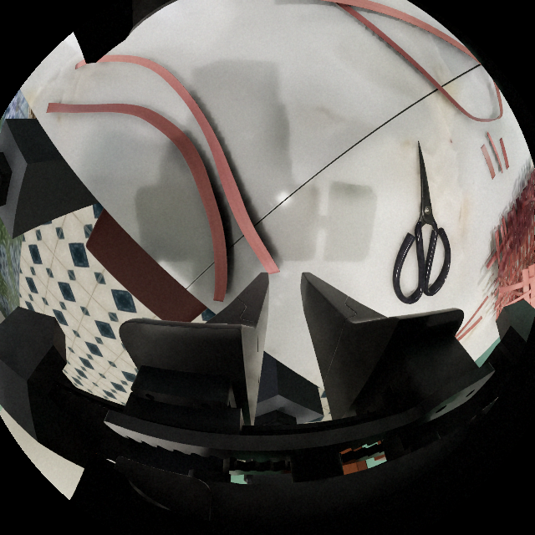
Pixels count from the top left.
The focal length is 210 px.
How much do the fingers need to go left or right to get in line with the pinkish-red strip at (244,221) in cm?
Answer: 2.5 to the left
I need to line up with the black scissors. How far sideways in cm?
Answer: 13.9 to the right
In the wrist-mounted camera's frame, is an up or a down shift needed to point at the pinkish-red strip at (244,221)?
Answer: up
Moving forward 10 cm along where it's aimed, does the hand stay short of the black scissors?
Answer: No.
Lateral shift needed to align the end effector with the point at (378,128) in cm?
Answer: 8.3 to the right
